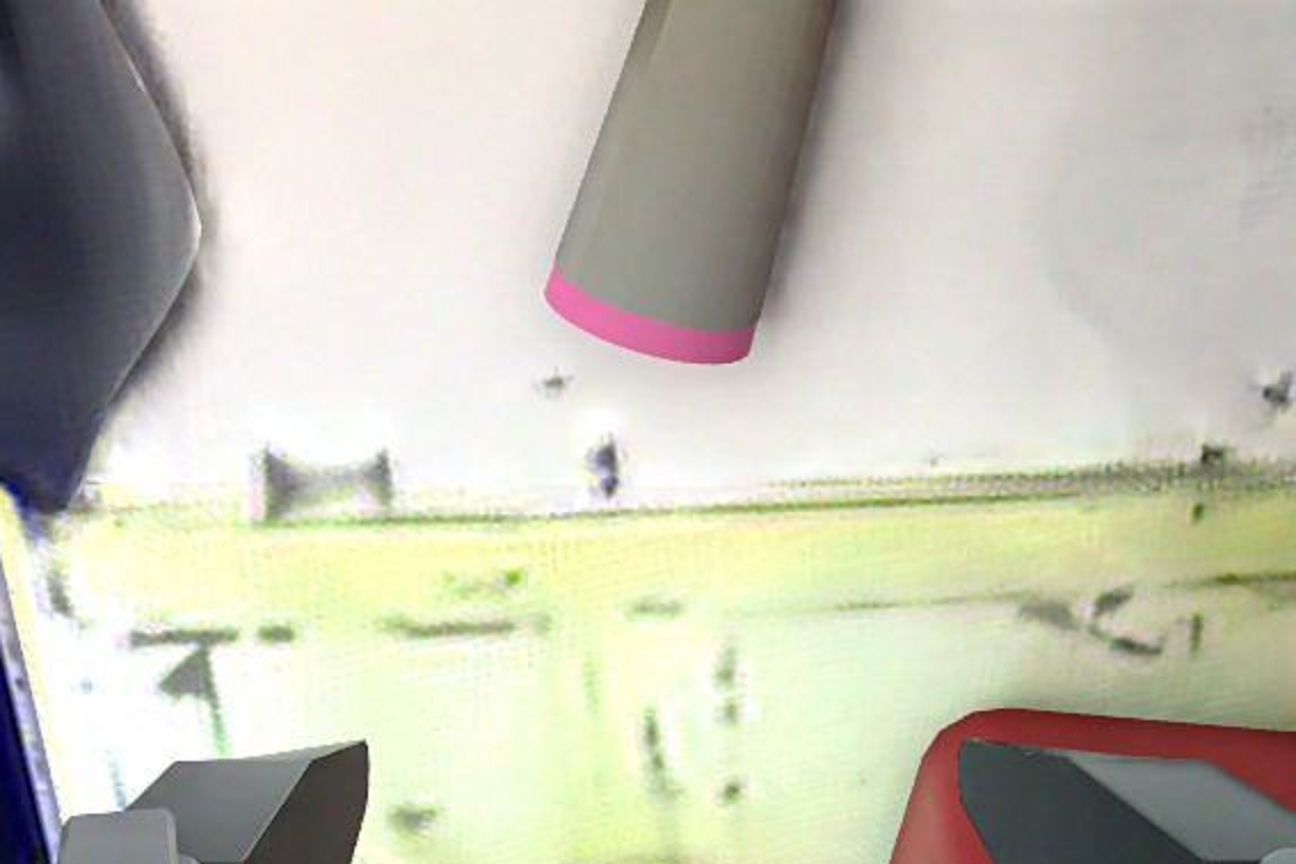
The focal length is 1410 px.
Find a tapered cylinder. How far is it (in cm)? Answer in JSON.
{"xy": [730, 152], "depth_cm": 31.5}
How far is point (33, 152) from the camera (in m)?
0.35
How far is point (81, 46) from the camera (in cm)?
35.6
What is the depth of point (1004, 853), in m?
0.14
